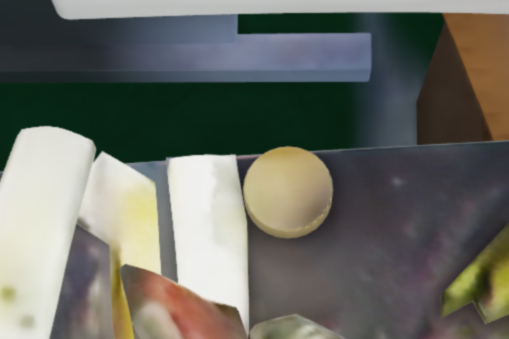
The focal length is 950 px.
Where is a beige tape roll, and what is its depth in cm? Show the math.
Location: (273, 198)
Edge pixels: (288, 147), (288, 237)
Size in the image = 237 − 147 = 90 px
Real size ≈ 6.1 cm
Depth = focal length × real size / size in the image = 950 × 6.1 / 90 = 64.4 cm
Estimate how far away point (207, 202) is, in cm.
63.7
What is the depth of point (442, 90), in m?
1.178
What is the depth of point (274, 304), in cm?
63.4
